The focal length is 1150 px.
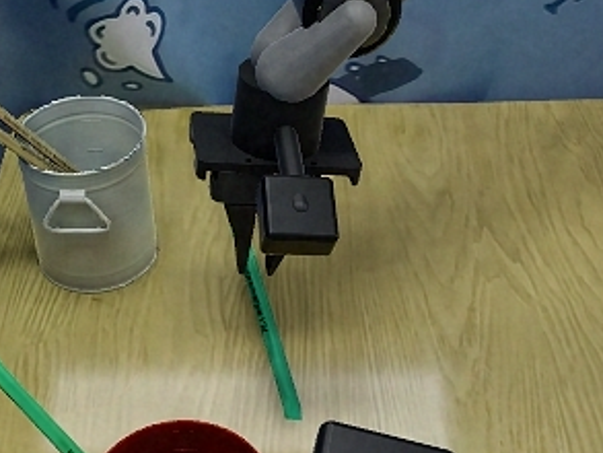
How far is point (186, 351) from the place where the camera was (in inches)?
32.33

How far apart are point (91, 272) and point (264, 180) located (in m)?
0.25

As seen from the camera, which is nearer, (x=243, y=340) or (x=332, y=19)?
(x=332, y=19)

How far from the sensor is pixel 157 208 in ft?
3.08

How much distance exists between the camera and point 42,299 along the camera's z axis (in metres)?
0.86

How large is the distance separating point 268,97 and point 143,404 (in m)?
0.24

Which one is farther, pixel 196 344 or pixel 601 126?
pixel 601 126

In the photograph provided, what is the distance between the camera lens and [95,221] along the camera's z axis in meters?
0.82

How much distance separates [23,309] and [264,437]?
0.22m

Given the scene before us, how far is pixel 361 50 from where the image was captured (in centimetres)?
67.2

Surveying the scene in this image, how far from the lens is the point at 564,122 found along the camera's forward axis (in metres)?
1.02

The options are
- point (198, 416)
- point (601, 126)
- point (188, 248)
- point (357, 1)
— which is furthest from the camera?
point (601, 126)

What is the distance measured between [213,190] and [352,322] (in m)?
0.19

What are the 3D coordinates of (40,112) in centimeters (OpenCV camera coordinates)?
(-19.6, -8.5, 84.7)

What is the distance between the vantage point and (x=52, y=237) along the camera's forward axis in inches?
32.88

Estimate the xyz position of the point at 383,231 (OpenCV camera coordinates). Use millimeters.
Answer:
(64, 4, 916)

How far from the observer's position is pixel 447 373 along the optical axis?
2.646 ft
